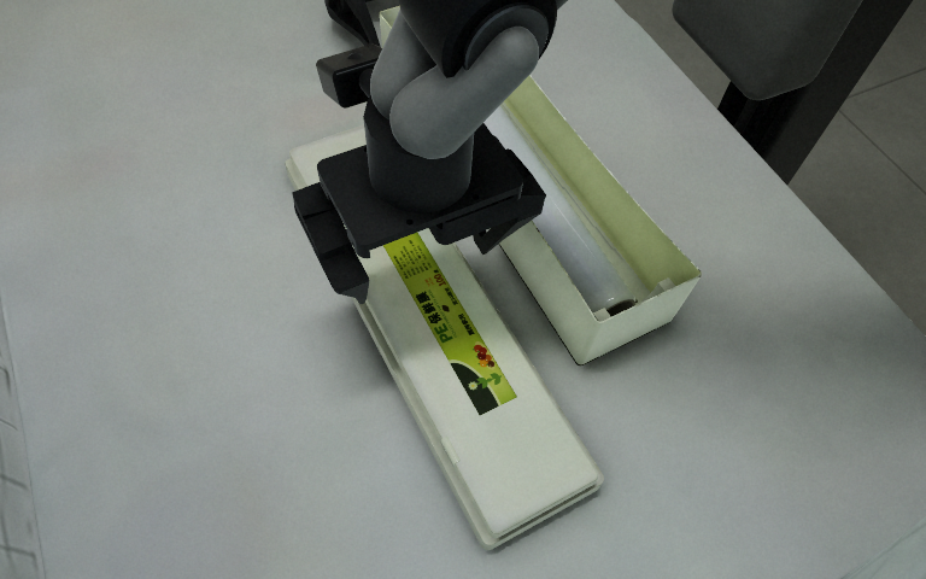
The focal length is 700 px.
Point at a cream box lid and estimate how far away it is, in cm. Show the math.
Pixel: (467, 431)
Endpoints: (410, 410), (521, 347)
Size in the image = √((521 - 410)² + (410 - 347)²) = 128 px
Real size ≈ 8.6 cm
Depth = focal length · real size / size in the image = 700 · 8.6 / 128 = 47.0 cm
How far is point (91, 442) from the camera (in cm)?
45.2
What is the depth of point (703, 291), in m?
0.535
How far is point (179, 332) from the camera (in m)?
0.497
